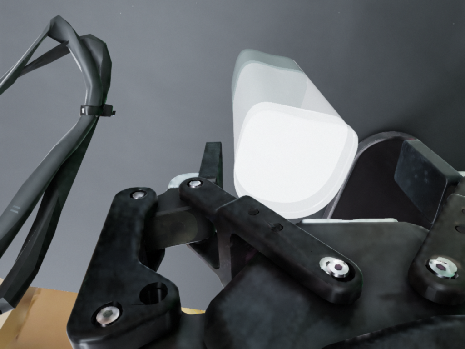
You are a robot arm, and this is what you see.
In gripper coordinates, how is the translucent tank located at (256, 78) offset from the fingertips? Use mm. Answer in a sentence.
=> The displacement from the fingertips to the translucent tank located at (256, 78) in the end-effector frame is 19 mm left, 9 mm up and 115 mm forward.
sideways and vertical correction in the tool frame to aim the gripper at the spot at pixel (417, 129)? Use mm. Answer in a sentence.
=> To line the gripper up with the spot at pixel (417, 129) in its own frame, it should move 204 mm right and 90 mm down.
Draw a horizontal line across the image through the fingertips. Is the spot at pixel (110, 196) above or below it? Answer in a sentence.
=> In the image, the spot at pixel (110, 196) is below the fingertips.
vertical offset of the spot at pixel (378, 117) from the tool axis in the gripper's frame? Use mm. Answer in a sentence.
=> The up/down move of the end effector in its own frame that lines it up with the spot at pixel (378, 117) is 73 mm down.
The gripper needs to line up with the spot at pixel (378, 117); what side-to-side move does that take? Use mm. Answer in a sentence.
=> Laterally, the spot at pixel (378, 117) lies away from the gripper tips by 149 mm right.
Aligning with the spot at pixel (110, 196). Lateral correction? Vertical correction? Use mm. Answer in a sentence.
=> Relative to where the gripper currently aims, the spot at pixel (110, 196) lies 221 mm left and 194 mm down.
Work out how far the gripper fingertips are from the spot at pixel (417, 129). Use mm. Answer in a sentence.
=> The spot at pixel (417, 129) lies roughly 339 mm from the fingertips.
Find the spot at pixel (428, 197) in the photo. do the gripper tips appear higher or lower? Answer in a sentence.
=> In the photo, the gripper tips appear higher than the spot at pixel (428, 197).
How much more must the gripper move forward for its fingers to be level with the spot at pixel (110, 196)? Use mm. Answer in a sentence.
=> Along the gripper's pointing direction, the spot at pixel (110, 196) lies ahead of the fingertips by 249 mm.
